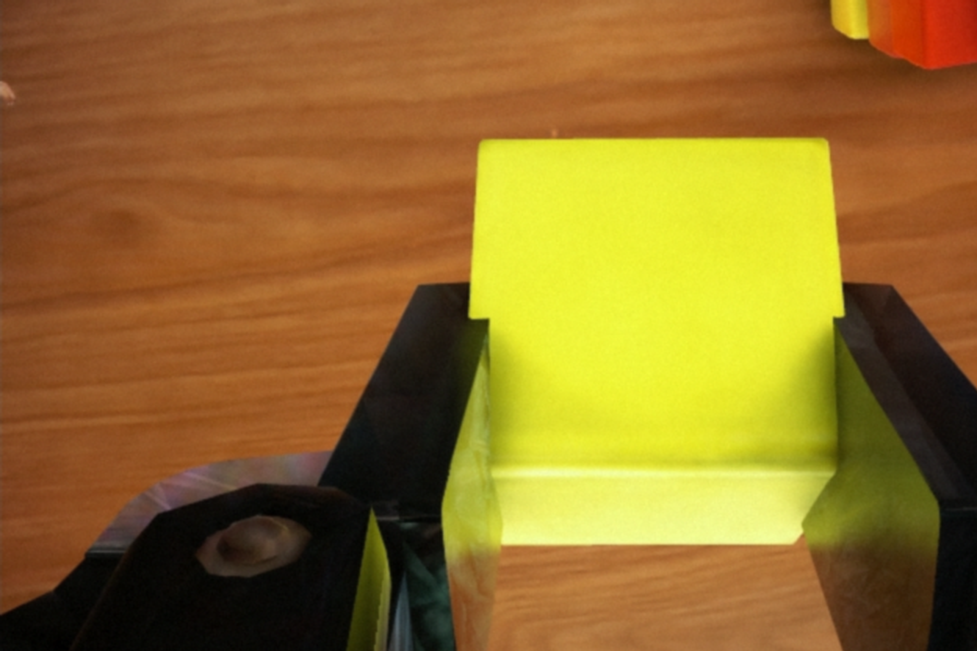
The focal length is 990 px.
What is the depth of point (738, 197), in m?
0.08
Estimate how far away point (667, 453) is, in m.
0.07
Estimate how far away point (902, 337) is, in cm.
7.3
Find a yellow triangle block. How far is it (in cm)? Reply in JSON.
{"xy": [608, 298], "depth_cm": 7.7}
